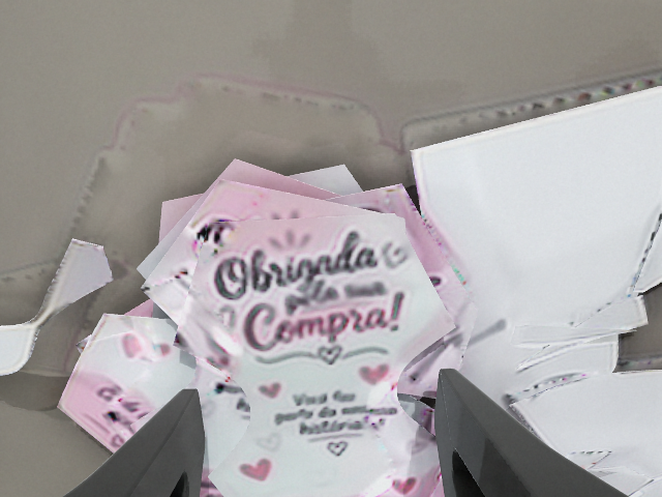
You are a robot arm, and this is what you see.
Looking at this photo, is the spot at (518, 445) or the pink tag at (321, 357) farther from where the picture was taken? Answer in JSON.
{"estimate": "pink tag at (321, 357)"}
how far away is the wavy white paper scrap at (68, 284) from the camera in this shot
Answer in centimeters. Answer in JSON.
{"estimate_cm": 10}
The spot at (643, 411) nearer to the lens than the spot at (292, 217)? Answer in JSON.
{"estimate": false}
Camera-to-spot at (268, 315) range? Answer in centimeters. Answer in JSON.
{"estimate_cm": 11}
